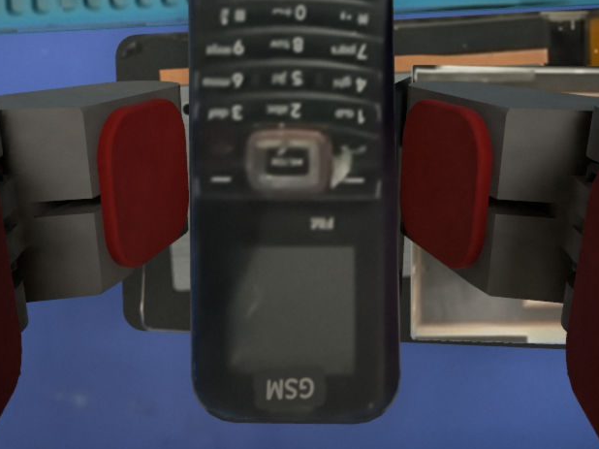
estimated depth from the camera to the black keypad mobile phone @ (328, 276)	14.2 cm.
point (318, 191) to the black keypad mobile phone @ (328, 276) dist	2.0 cm.
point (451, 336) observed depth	17.0 cm.
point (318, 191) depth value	14.1 cm.
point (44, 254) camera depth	10.6 cm.
